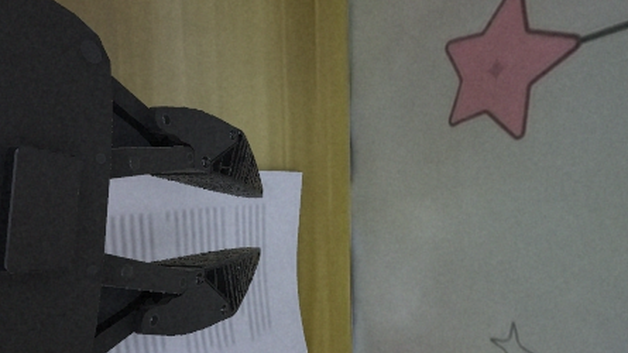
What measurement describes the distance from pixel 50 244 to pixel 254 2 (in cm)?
35.0

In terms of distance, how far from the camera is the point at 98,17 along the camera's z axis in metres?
0.30

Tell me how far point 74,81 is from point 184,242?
25.6 centimetres

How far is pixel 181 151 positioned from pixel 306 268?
0.941 ft

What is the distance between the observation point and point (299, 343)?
1.184 ft

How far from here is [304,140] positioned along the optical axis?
38.4 cm

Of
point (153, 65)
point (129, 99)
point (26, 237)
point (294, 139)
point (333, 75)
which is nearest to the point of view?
point (26, 237)

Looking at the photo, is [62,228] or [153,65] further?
[153,65]

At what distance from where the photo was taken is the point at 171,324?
0.11 metres

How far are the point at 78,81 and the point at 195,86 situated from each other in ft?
0.89

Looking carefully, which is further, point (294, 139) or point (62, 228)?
point (294, 139)

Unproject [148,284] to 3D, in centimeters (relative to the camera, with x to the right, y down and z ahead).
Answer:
(-5.1, 3.4, 10.6)

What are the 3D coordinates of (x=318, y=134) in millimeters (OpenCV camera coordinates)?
(6, -47, 394)

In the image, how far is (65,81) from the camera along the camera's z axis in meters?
0.07

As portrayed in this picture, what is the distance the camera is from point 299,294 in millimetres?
377

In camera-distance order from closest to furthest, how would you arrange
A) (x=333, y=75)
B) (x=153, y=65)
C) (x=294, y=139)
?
(x=153, y=65), (x=294, y=139), (x=333, y=75)

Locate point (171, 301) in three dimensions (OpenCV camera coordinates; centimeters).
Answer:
(-4.8, 4.3, 11.5)

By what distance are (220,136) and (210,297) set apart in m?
0.07

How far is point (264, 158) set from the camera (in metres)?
0.36

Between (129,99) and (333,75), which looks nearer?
(129,99)

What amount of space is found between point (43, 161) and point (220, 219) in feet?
0.87

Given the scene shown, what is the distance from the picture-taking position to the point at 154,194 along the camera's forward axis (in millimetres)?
298

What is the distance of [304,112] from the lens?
0.39 m
